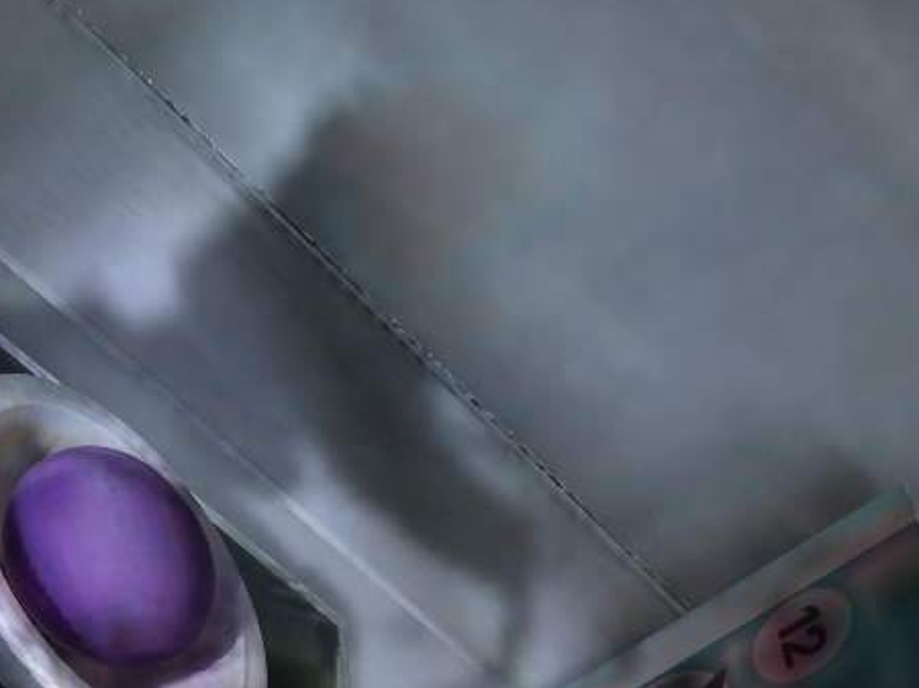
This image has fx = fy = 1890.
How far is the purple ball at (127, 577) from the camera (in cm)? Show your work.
Actual size ≈ 8.3 cm
Edge pixels: (24, 474), (193, 644)
Size in the image = sqrt((193 - 24)^2 + (644 - 474)^2) = 240 px
Distance from the camera = focal length * actual size / size in the image = 1890 * 8.3 / 240 = 65.4 cm
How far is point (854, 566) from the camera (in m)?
0.870
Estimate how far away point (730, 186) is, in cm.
84.6
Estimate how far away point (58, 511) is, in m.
0.640
